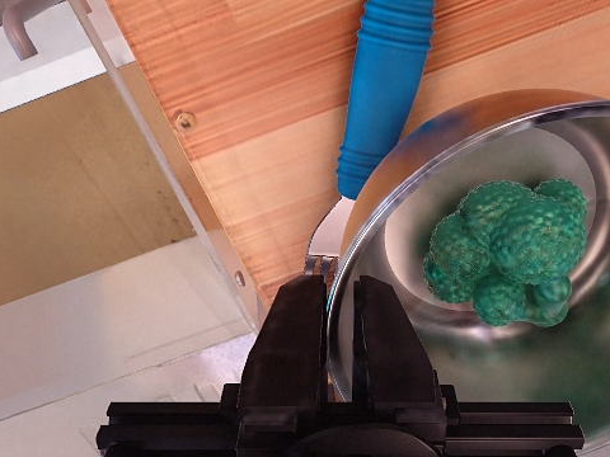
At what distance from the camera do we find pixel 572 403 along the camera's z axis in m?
0.193

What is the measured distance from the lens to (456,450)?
0.414 feet

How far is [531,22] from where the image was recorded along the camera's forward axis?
0.203 m

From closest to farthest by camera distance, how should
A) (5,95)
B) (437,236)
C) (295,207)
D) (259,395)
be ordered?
(259,395), (437,236), (295,207), (5,95)

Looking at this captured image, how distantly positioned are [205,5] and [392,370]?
0.133 metres

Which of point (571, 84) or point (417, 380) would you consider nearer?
point (417, 380)

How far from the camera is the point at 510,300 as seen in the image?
0.172 meters

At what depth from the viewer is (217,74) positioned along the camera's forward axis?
206 mm

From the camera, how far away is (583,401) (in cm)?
19.2

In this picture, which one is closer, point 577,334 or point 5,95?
point 577,334

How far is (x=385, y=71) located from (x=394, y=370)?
105 millimetres

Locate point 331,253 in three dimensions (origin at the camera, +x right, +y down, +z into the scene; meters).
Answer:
(0.011, 0.010, 0.242)

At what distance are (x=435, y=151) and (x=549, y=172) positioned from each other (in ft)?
0.219

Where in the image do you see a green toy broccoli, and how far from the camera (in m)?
[530, 241], 0.162 m

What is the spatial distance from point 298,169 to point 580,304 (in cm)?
11.2

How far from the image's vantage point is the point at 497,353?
0.700ft

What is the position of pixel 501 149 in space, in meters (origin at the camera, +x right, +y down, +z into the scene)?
(0.060, -0.024, 0.181)

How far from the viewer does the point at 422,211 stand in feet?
0.626
